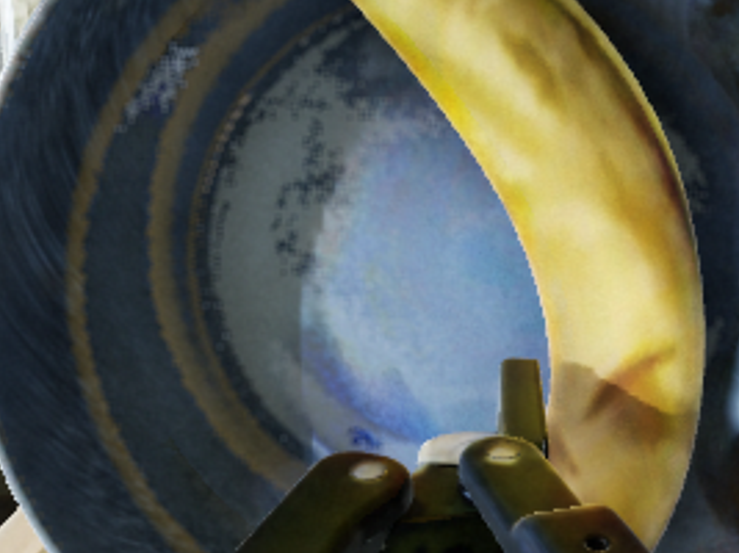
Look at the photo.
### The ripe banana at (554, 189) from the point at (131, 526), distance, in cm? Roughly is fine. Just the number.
11

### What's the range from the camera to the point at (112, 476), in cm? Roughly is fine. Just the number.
19

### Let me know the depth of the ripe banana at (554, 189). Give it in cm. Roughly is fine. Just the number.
16

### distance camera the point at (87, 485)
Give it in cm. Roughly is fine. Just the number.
18

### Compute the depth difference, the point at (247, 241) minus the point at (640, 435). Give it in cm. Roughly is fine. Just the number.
4

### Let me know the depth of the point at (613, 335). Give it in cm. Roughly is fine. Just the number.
16

